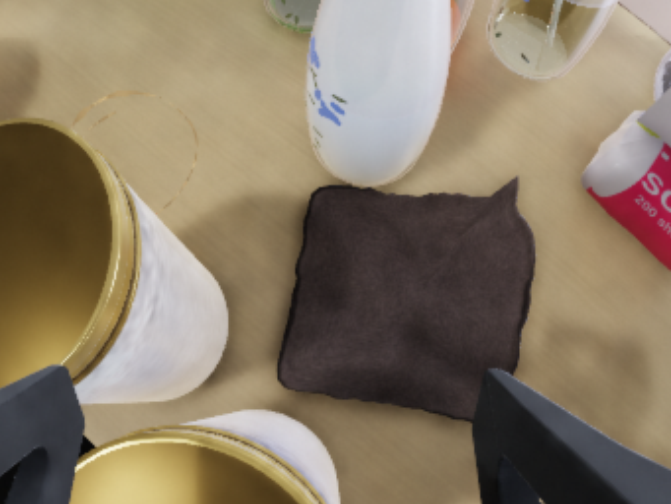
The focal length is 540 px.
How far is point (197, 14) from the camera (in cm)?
35.0
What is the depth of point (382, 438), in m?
0.291
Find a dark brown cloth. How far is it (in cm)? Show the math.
Position in the image: (447, 298)
Edges: (295, 264), (528, 305)
Span in pixels = √((528 - 295)² + (305 - 264)²) = 237 px
Actual span ≈ 13.9 cm
Distance from the camera = focal length × actual span / span in pixels = 540 × 13.9 / 237 = 31.7 cm
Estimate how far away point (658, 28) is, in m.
0.352
